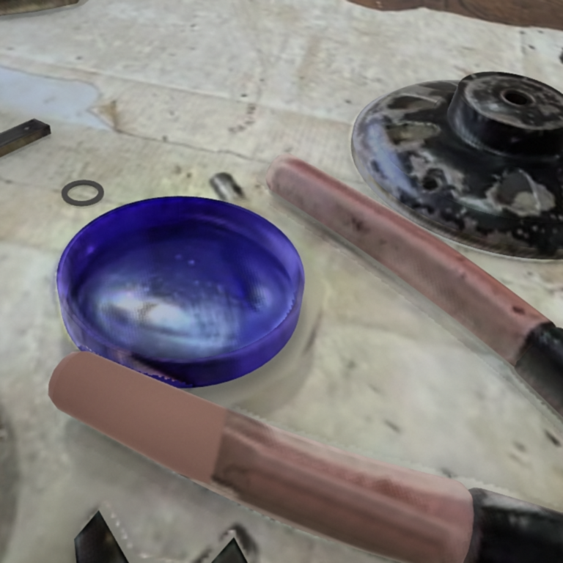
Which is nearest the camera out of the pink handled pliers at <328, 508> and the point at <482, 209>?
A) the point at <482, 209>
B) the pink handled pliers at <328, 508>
B)
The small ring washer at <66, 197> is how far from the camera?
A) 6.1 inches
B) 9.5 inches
B)
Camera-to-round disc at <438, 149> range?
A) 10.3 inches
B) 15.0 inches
A)
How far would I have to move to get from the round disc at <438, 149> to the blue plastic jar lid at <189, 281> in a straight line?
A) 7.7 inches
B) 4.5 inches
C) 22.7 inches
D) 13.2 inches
B)
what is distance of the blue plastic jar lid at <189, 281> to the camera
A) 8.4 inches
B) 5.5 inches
A)
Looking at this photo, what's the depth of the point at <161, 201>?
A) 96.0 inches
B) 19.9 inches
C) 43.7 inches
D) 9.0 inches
D)
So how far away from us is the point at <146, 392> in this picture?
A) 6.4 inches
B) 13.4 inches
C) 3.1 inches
A)
